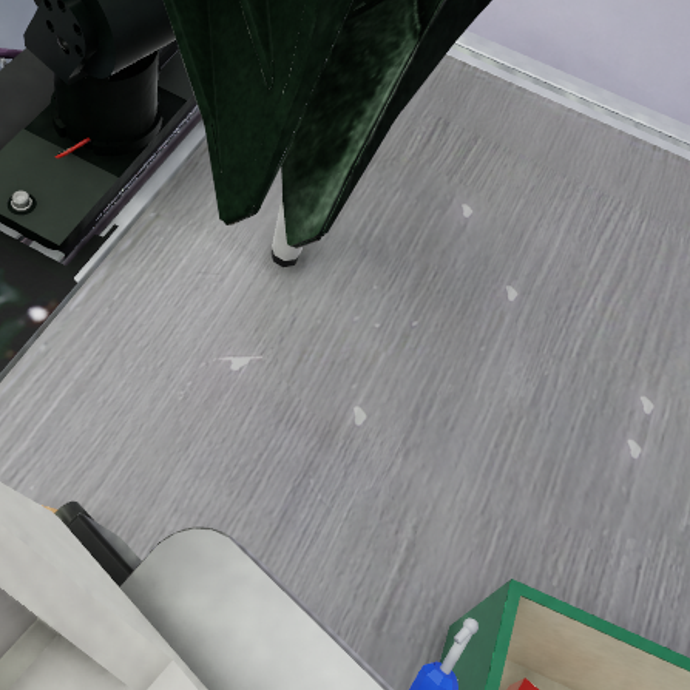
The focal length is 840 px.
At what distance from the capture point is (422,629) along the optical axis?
1.376 feet

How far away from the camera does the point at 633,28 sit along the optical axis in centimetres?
67.3

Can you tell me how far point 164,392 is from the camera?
45.4 cm

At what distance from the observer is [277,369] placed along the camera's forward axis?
475 mm

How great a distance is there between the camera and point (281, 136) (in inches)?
7.84

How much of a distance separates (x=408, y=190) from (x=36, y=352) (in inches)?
10.45

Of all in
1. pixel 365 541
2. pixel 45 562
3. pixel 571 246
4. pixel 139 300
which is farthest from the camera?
pixel 571 246

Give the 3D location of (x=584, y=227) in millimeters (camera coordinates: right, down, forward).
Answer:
(159, -80, 577)

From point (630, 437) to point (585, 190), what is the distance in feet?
0.613

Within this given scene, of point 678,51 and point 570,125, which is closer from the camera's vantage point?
point 570,125

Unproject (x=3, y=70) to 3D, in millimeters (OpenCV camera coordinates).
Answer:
(-227, -183, 528)

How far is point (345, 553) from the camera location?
43.0 cm

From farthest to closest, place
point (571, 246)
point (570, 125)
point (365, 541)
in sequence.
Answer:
point (570, 125)
point (571, 246)
point (365, 541)

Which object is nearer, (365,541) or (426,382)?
(365,541)

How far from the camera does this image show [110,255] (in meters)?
0.492

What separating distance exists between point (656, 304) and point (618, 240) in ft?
0.172

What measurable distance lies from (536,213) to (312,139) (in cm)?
37.3

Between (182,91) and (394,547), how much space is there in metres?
0.315

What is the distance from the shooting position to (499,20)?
2.345 ft

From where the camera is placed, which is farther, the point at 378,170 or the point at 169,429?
the point at 378,170

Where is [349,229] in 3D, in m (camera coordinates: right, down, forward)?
(0.002, -0.075, 0.538)

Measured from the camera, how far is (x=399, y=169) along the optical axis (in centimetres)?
57.3
